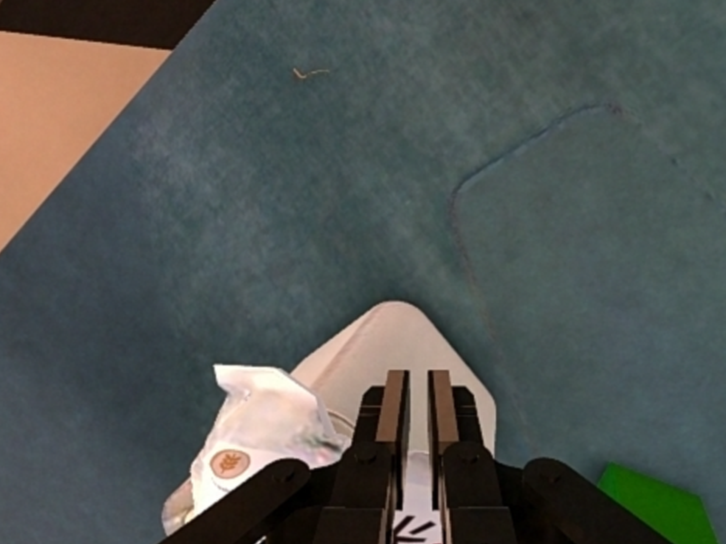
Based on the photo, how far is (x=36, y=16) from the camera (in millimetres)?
463

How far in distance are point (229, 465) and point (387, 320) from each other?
0.610ft

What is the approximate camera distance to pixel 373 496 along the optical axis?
4.51 inches

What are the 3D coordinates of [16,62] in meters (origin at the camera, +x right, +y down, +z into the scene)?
(-0.805, -0.495, 1.323)

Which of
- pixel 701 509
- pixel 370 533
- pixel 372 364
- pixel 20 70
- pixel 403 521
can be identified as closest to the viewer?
pixel 370 533

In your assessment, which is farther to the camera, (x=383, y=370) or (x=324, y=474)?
(x=383, y=370)

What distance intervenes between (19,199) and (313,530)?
1.607m

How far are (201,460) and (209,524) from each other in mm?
83

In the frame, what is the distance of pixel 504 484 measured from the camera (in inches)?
4.77

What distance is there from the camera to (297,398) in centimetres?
16.7

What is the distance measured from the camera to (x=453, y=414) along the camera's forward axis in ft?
0.463

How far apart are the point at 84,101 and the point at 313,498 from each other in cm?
140.8

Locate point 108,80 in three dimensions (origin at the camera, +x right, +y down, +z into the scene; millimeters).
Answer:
(-572, -440, 1259)

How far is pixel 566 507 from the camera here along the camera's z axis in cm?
10.7

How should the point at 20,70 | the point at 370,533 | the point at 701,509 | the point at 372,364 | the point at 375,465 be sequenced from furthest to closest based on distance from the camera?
the point at 20,70 > the point at 701,509 > the point at 372,364 > the point at 375,465 > the point at 370,533

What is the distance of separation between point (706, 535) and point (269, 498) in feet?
1.176

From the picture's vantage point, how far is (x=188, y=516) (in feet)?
0.972

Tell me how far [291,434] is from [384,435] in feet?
0.157

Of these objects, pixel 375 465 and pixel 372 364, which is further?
pixel 372 364

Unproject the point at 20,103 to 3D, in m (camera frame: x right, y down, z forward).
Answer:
(-0.813, -0.409, 1.357)

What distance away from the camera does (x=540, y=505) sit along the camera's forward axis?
11.1 centimetres

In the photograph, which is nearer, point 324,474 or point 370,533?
point 370,533

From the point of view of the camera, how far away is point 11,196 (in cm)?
146.2
